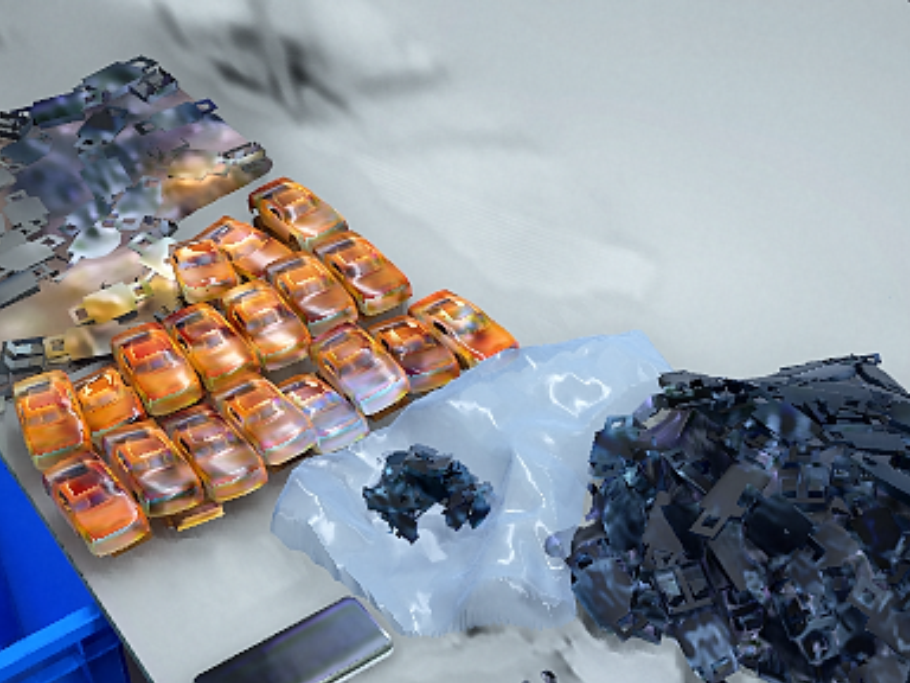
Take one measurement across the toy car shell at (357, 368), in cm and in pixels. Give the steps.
True span: about 6.0 cm
Opposite edges: (336, 389), (380, 346)
Span in the image = sqrt((380 - 336)^2 + (389 - 346)^2) = 62 px
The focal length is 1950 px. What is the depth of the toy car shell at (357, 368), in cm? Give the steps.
Depth = focal length * true span / span in the image = 1950 * 6.0 / 62 = 188.7 cm
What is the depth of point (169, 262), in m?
2.095
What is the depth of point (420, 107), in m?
2.322
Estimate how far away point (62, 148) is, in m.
2.313
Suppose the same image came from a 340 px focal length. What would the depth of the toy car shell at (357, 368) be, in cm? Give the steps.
Depth = focal length * true span / span in the image = 340 * 6.0 / 62 = 32.9 cm
